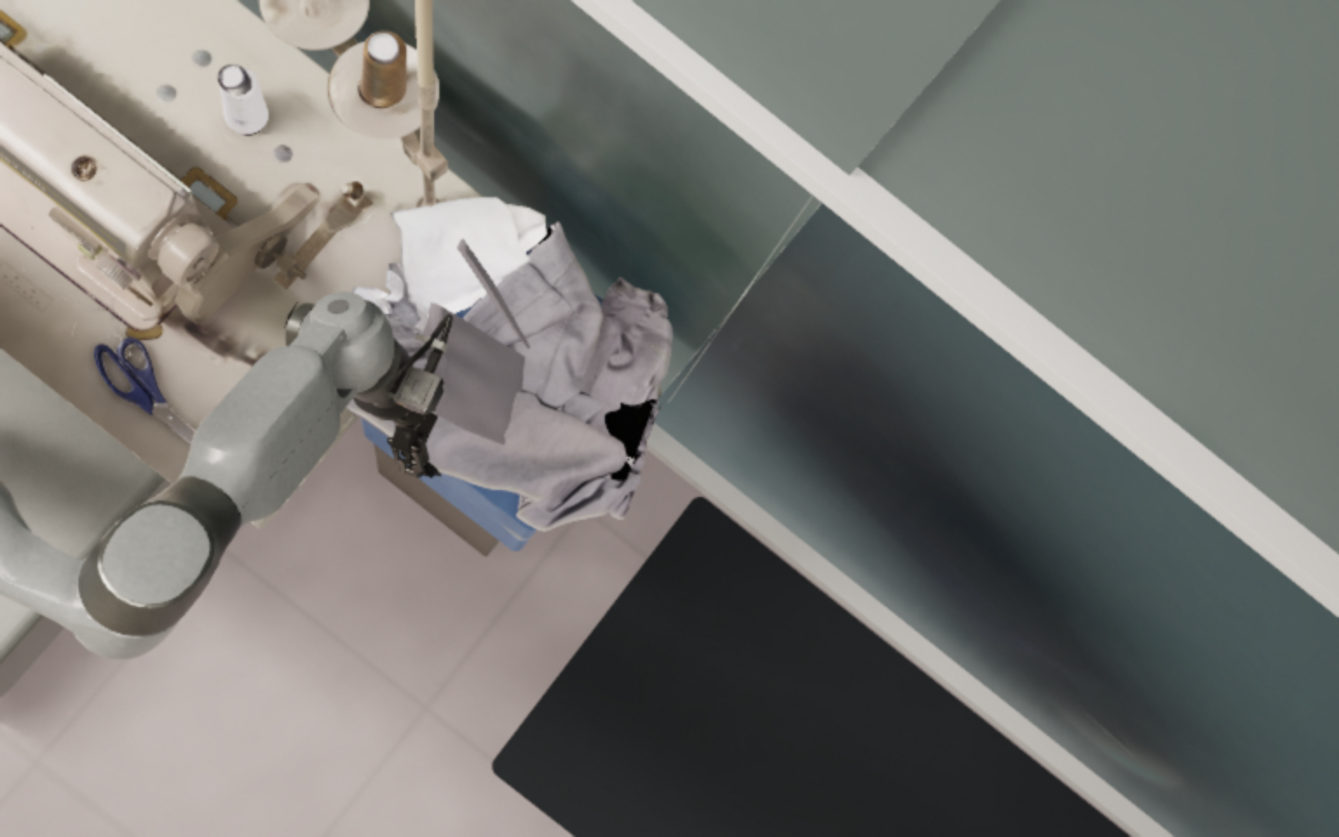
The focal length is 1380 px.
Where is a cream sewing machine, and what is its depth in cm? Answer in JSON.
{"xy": [175, 246], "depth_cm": 151.9}
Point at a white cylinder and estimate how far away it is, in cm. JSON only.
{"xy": [244, 112], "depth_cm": 170.0}
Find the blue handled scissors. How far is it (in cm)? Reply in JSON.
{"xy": [183, 429], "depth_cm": 167.9}
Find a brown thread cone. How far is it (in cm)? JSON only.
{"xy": [375, 84], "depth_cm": 154.5}
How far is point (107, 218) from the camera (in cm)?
151.1
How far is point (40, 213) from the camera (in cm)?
170.3
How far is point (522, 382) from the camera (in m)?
1.75
